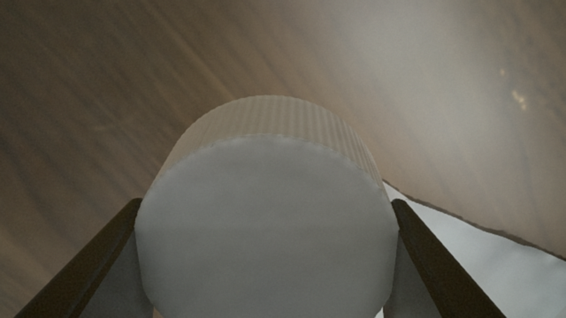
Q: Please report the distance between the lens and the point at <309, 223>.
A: 2.4 inches
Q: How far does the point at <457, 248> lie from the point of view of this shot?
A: 7.0 inches
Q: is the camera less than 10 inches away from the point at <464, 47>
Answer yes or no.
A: Yes
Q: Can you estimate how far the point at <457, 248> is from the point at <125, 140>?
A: 5.0 inches
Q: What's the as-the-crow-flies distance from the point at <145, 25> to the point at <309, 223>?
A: 4.4 inches
